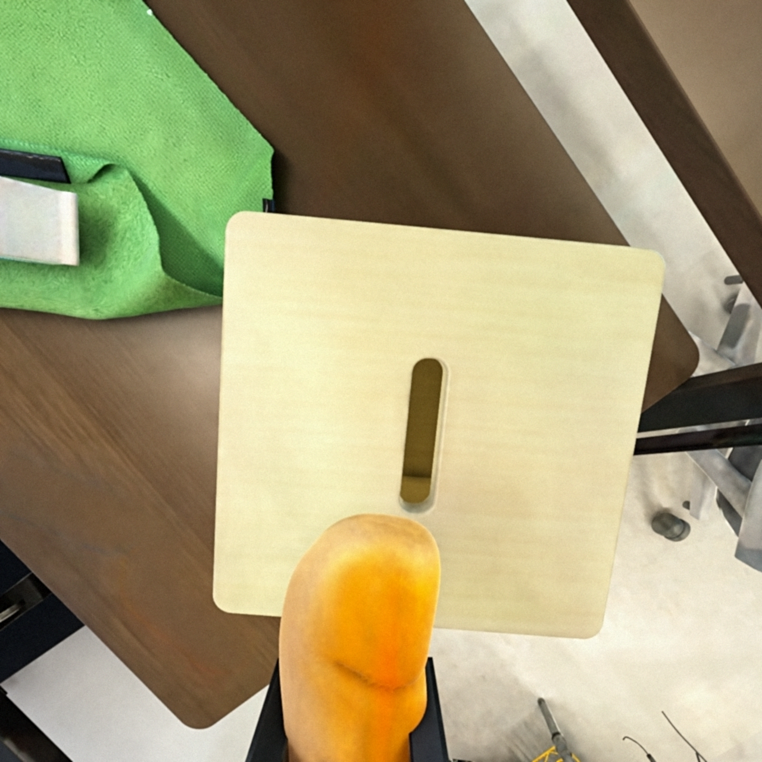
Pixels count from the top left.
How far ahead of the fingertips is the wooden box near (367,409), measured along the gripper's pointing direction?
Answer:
~46 millimetres
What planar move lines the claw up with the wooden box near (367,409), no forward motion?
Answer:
1 millimetre to the right and 64 millimetres up
